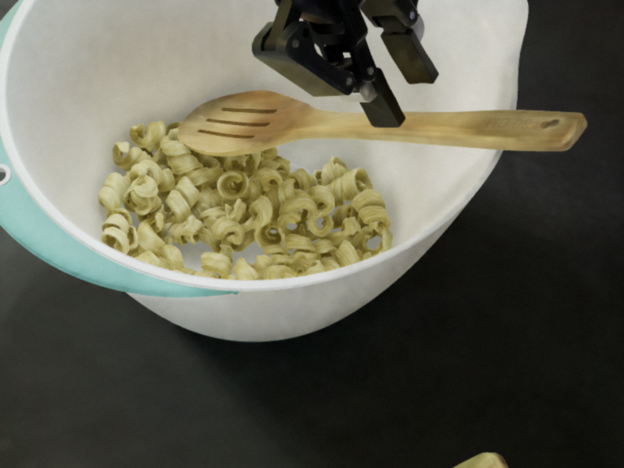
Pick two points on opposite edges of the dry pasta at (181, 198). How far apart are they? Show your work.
Real size ≈ 2.8 cm
Edge pixels: (171, 222), (190, 180)
Apparent size = √((190 - 171)² + (222 - 180)²) = 46 px
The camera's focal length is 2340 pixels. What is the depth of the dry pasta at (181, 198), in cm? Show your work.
Distance from the camera = focal length · real size / apparent size = 2340 · 2.8 / 46 = 142.4 cm
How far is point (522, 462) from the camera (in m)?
1.364
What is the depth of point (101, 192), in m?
1.408
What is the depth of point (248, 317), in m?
1.292
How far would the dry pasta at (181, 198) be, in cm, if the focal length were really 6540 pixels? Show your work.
Distance from the camera = focal length · real size / apparent size = 6540 · 2.8 / 46 = 398.1 cm
